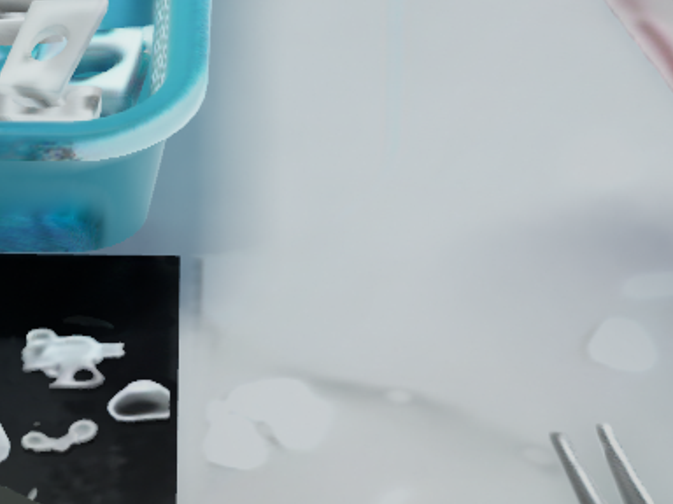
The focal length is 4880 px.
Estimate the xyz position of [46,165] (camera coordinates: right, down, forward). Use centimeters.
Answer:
(-7.9, -2.4, 133.3)

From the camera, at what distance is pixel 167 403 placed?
4.349ft

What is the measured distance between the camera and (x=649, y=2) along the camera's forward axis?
1.468m

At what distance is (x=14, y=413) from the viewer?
1.325 metres

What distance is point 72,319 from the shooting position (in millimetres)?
1353

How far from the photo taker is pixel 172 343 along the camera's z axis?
134.7 cm

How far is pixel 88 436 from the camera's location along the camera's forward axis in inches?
51.77

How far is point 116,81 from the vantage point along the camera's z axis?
1.426 meters

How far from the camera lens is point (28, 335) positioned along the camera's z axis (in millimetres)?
1348
